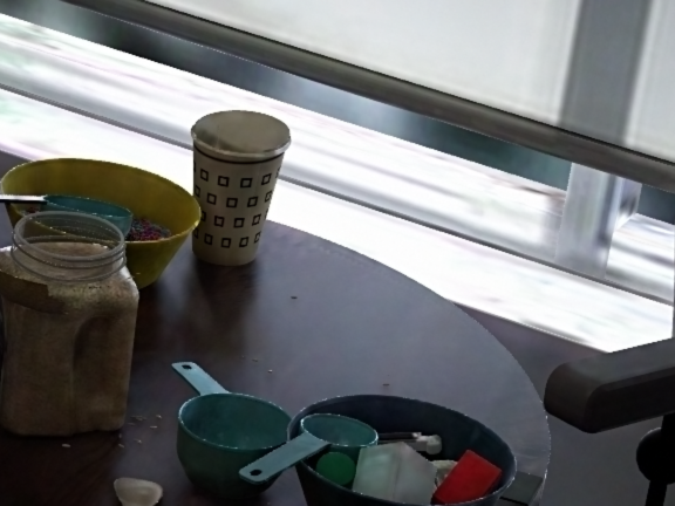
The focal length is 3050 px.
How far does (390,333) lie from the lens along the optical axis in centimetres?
262.6

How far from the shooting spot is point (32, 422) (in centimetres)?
235.2

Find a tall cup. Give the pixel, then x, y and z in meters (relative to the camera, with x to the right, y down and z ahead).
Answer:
(245, 187), at (-0.080, -0.057, 2.665)

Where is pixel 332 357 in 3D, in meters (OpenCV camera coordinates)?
(-0.004, 0.088, 2.567)

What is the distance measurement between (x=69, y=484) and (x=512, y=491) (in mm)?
350

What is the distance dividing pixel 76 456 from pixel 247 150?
0.47m

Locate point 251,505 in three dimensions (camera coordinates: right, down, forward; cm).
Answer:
(-6.5, 19.2, 231.6)

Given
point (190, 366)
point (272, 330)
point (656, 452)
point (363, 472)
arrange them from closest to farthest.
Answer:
1. point (656, 452)
2. point (363, 472)
3. point (190, 366)
4. point (272, 330)

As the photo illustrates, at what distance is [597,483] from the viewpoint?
125.05 inches

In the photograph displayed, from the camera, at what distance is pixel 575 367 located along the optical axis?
162.5cm

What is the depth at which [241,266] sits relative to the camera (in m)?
2.71

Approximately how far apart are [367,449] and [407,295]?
0.45 metres

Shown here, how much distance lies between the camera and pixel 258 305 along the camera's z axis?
8.663 ft

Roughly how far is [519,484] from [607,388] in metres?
0.80

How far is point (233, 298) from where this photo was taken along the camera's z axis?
104.18 inches

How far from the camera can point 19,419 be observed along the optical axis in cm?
234.9

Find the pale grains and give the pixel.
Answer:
[31, 294]

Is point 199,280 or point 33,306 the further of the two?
point 199,280
